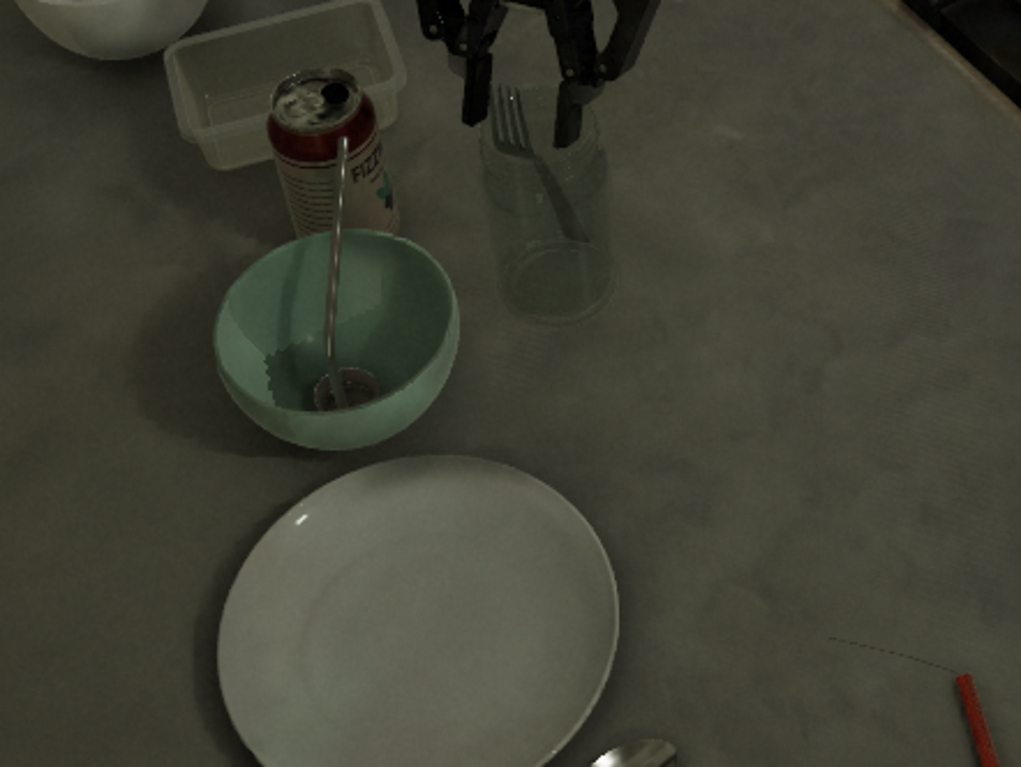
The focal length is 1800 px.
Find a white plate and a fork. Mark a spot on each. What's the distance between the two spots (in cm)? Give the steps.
White plate: at (525, 615), depth ≈ 94.2 cm
Fork: at (527, 149), depth ≈ 97.4 cm
Gap in the image plane ≈ 24.6 cm
Depth gap = 97.4 - 94.2 = 3.2 cm
Straight-line distance = sqrt(gap in the image plane^2 + depth gap^2) = sqrt(24.6^2 + 3.2^2) = 24.8 cm
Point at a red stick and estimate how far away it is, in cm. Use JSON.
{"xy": [962, 682], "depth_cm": 89.8}
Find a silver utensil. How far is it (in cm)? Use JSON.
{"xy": [345, 380], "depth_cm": 105.3}
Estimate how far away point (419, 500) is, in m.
0.991
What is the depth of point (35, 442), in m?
1.048
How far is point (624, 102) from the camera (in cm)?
121.6
